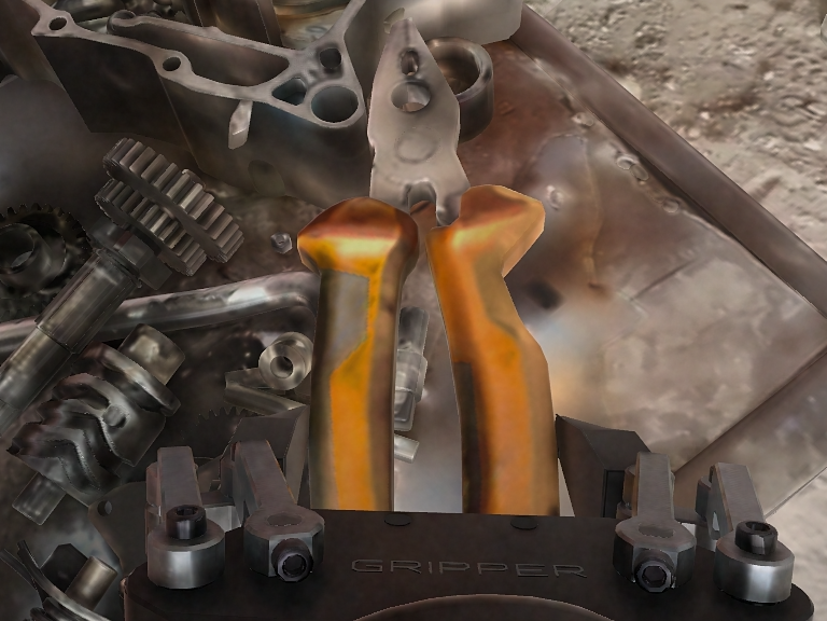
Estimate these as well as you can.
Question: How far the fingers are from the steel gear shaft at (181, 239), in centimeters? A rough figure will do. Spell it out.
Answer: fifteen centimetres

Question: How far the fingers are from the metal shift drum at (130, 391), in centimeters? A rough figure will do. Spell it out.
Answer: fourteen centimetres

